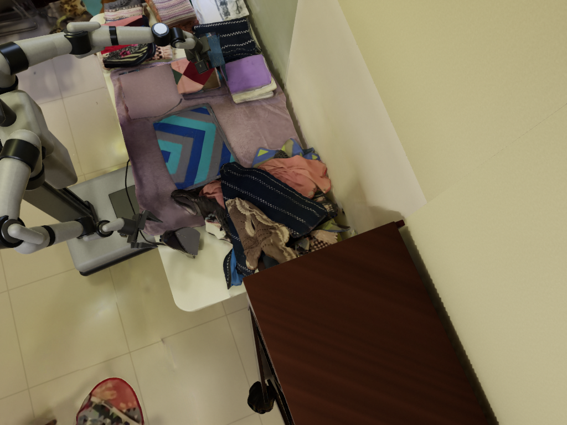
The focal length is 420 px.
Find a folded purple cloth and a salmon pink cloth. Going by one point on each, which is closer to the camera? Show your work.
Folded purple cloth: pixel (237, 70), depth: about 187.6 cm
Salmon pink cloth: pixel (295, 172), depth: about 170.5 cm
Compare the depths: 170.5 < 187.6
Closer to the camera: salmon pink cloth
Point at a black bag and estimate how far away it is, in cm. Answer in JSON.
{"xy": [262, 408], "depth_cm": 164.2}
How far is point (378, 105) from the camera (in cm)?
114.3
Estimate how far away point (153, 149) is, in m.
1.810
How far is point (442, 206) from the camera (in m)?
0.983
